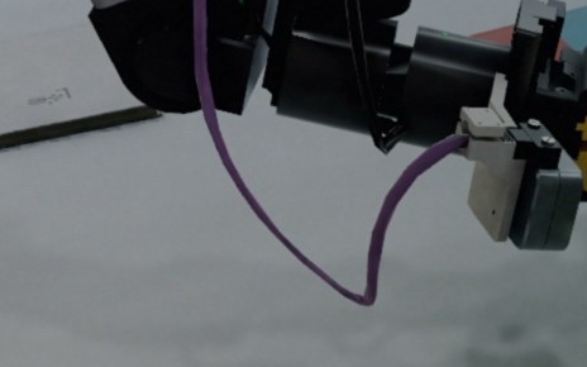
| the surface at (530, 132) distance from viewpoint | 1.45 m |
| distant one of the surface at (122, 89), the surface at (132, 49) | the surface at (122, 89) |
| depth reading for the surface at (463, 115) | 1.44 m |
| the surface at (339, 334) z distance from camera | 1.60 m |
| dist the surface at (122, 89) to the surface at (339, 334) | 0.34 m |
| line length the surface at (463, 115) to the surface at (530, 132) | 0.03 m |
